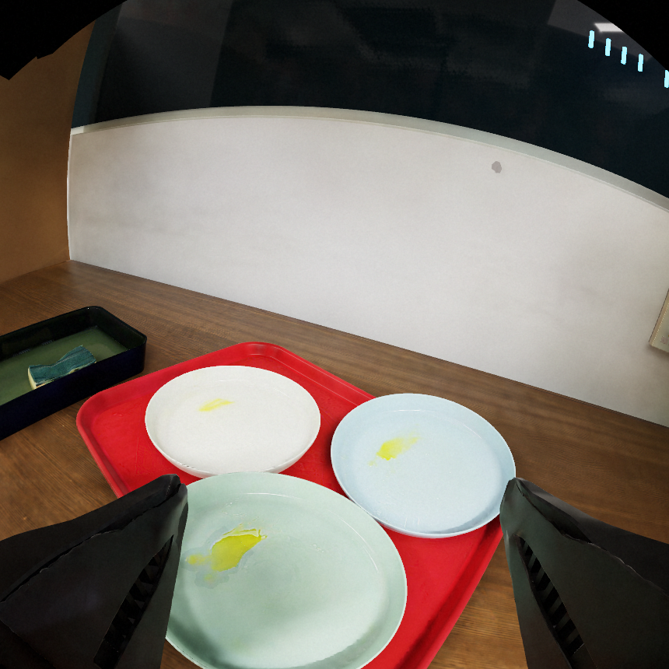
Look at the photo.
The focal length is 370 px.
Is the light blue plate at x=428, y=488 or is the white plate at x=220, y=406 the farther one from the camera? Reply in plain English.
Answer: It would be the white plate.
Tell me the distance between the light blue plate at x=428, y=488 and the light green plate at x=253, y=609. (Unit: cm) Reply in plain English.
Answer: 19.5 centimetres or so.
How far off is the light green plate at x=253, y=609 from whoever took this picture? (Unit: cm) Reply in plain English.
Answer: 18.6 centimetres.
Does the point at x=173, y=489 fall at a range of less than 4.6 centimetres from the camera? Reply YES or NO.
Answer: NO
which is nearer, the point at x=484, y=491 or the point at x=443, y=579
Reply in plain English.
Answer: The point at x=443, y=579 sits closer.
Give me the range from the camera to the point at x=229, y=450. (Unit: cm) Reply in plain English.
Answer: It's about 33.9 centimetres away.
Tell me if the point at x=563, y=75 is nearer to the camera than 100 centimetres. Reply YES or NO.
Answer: YES
